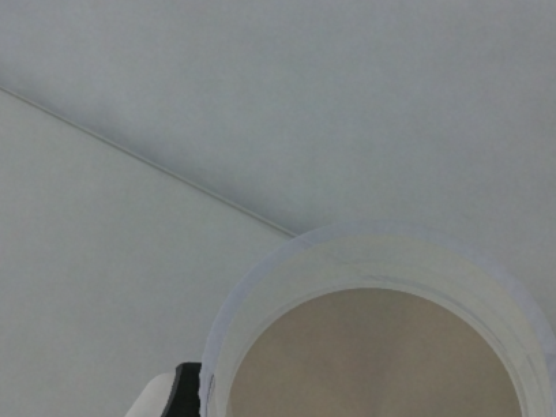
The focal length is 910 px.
**How far away does the surface at [156, 18] sit from the point where this was shot (centimeters)?**
about 46.1 cm

**How far is the surface at [360, 75] away from the surface at [406, 60] (centimeters)?**
about 3.1 cm

**What's the range from the camera to the surface at [273, 162] (centimeters)?**
about 51.1 cm

